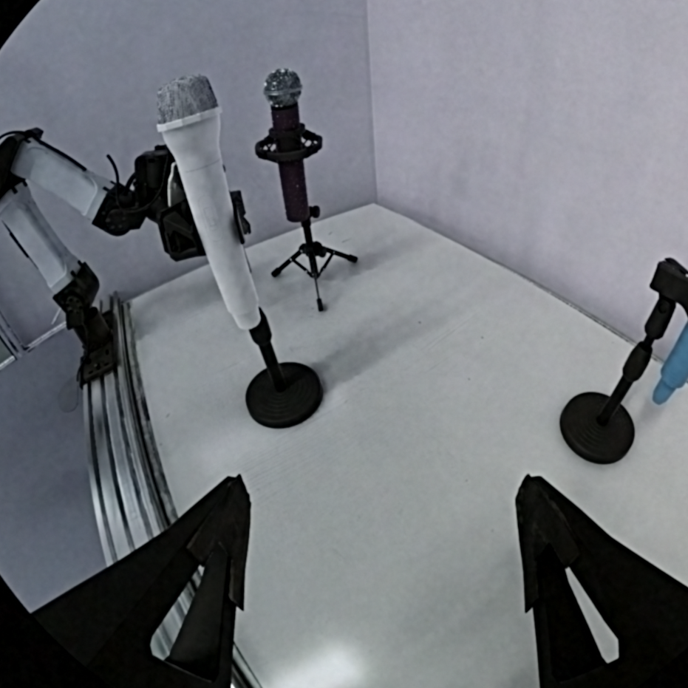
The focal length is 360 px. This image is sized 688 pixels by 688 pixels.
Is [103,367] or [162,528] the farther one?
[103,367]

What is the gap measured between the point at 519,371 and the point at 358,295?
0.316 m

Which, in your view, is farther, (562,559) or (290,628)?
(290,628)

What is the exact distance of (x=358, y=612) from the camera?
0.287 meters

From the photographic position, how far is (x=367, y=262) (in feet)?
2.428

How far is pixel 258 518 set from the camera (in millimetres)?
375

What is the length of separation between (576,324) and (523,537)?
1.861 ft

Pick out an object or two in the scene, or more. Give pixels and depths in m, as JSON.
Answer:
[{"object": "black tripod stand", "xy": [285, 147], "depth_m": 0.433}, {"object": "white microphone", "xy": [182, 115], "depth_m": 0.197}, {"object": "purple glitter microphone", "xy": [284, 93], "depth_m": 0.372}]

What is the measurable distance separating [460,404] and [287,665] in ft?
1.230

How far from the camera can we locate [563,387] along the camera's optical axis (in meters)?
0.443

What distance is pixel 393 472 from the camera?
1.309ft

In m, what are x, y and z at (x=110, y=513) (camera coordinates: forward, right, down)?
(0.363, -0.302, 0.213)

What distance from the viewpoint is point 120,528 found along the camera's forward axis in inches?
13.69

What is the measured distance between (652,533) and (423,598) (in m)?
0.275

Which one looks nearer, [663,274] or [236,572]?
[236,572]

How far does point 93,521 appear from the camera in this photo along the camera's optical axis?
1.206ft

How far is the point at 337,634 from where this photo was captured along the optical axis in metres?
0.272

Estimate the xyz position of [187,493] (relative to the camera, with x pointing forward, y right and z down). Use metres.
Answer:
(0.405, -0.201, 0.187)
